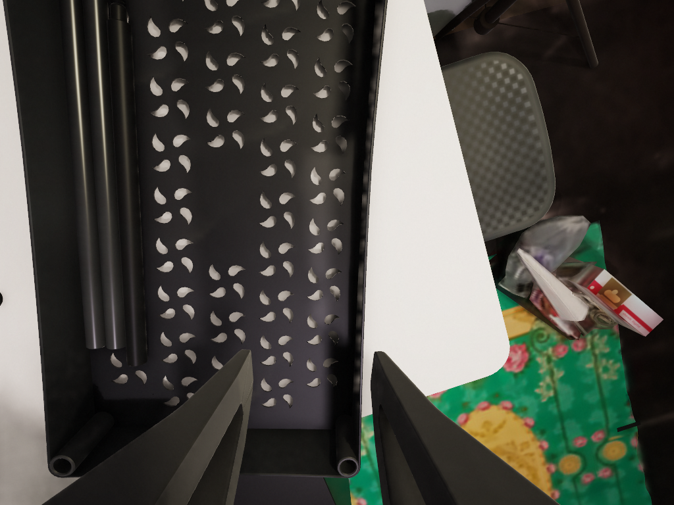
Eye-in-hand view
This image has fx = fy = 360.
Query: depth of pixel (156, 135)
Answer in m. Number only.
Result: 0.230
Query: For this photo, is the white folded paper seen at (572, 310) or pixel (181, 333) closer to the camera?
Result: pixel (181, 333)
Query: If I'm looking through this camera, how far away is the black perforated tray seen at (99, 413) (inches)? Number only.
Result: 10.2
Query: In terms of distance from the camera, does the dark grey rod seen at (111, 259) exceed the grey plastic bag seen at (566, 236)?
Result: no
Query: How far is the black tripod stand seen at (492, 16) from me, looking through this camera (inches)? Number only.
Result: 28.9
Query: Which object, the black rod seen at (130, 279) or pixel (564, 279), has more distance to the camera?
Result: pixel (564, 279)
